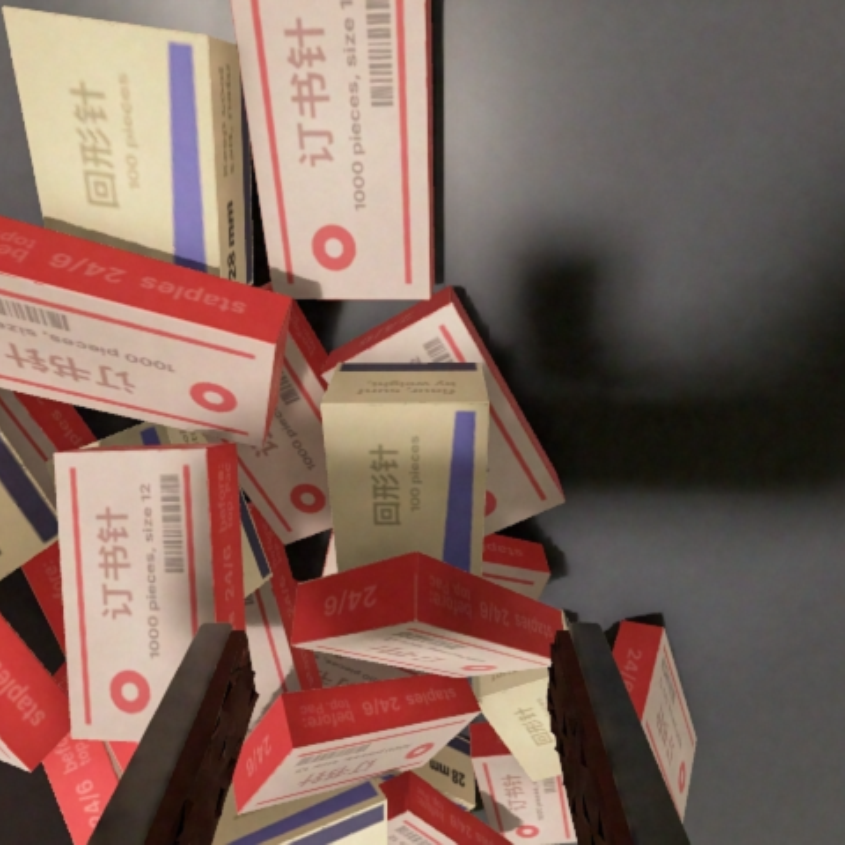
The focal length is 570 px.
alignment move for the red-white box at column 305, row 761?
2.8 centimetres left; 6.8 centimetres down
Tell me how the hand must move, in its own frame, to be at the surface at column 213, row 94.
3.6 centimetres left; 9.0 centimetres up; 5.3 centimetres forward
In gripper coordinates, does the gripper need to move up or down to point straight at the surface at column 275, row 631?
Down
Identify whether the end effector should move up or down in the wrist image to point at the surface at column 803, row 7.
Up
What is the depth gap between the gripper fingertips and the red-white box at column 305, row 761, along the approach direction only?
Around 2.9 centimetres
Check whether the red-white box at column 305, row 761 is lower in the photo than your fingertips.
Yep
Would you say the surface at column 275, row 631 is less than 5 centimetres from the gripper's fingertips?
Nope
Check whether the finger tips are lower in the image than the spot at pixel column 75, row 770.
Nope
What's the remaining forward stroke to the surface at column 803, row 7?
Around 7.3 centimetres
